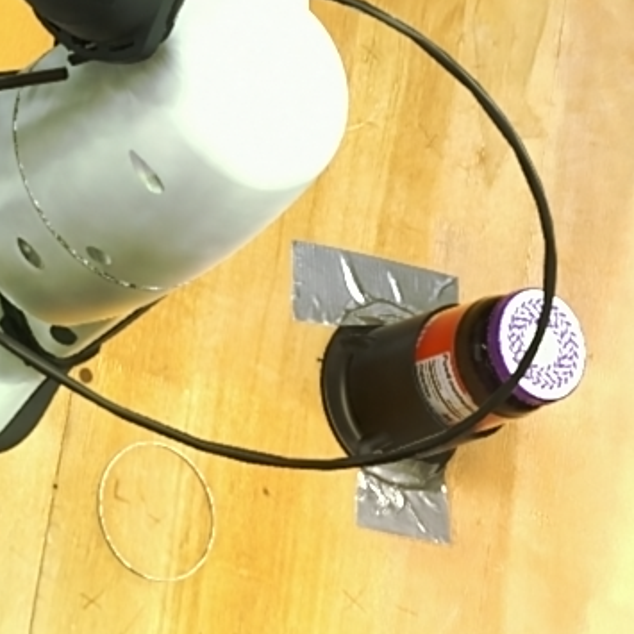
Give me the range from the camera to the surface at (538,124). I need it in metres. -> 2.75 m
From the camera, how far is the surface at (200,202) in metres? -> 1.75 m
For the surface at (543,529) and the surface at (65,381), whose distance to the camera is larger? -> The surface at (543,529)
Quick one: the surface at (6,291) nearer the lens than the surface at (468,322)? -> Yes
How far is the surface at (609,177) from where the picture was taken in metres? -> 2.78 m
